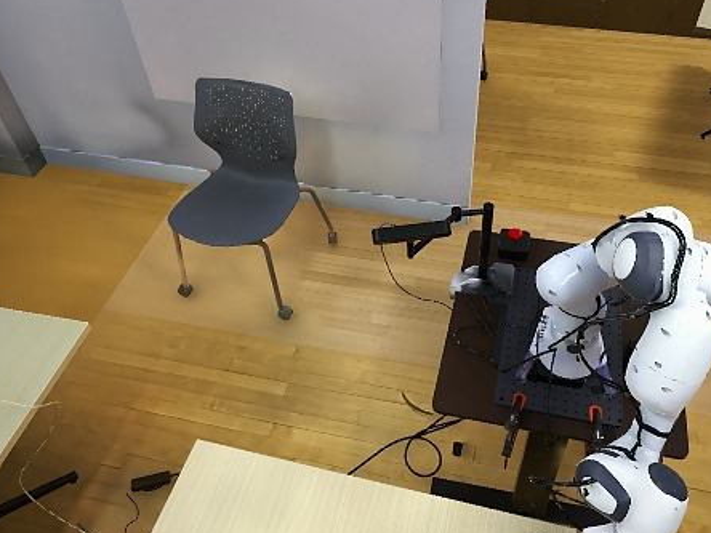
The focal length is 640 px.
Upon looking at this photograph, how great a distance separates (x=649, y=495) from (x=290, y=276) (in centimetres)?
206.5

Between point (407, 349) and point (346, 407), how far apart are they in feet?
1.14

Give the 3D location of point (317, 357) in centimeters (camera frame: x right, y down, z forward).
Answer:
(-14.8, 36.7, 259.5)

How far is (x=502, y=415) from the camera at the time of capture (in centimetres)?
154.2

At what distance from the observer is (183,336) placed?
8.920 ft

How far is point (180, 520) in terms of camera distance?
147.0cm

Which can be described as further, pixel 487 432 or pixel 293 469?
pixel 487 432

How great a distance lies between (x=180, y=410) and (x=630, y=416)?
164.9 cm

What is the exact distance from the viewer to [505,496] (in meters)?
2.07

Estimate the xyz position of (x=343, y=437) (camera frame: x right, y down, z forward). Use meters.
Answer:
(-0.041, 0.622, 2.349)

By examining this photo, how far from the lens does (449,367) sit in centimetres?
164.6

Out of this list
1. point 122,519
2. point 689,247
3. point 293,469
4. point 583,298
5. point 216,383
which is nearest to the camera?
point 689,247

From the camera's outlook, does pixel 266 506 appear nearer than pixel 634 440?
No

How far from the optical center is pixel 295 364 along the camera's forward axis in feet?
8.47

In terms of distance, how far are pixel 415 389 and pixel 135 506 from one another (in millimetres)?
1054

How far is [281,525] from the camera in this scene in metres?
1.44

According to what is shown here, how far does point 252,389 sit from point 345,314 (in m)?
0.50

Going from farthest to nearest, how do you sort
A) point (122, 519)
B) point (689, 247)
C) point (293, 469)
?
point (122, 519) → point (293, 469) → point (689, 247)

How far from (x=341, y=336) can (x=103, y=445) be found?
3.163 feet

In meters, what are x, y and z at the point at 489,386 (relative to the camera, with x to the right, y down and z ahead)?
(0.337, 0.302, 1.598)

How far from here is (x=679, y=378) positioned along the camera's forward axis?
0.95m

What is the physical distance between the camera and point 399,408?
7.903 feet

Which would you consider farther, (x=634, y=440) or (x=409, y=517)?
(x=409, y=517)
